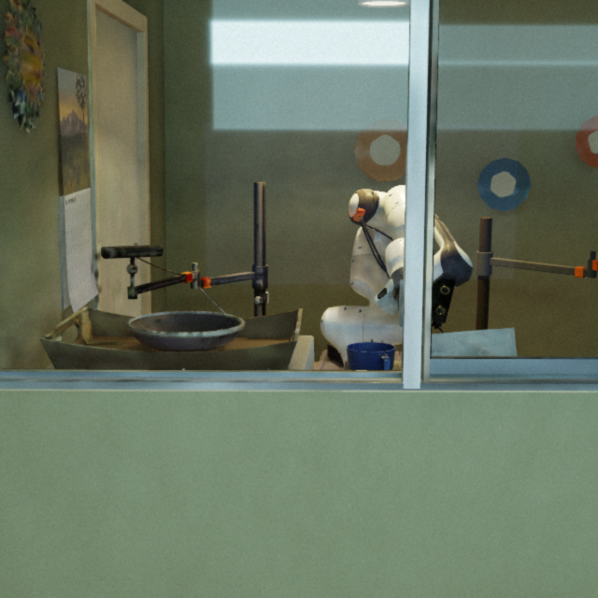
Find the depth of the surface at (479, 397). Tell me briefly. Roughly 175 cm from the viewpoint.
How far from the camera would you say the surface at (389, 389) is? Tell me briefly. Around 174 cm.
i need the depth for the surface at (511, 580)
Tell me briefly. Its depth is about 180 cm.
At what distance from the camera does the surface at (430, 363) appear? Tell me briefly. I'd say 179 cm.
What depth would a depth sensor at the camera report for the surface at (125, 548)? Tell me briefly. Roughly 180 cm from the viewpoint.
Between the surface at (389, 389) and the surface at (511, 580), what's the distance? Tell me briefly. ~42 cm
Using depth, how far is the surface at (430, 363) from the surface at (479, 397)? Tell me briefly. approx 11 cm
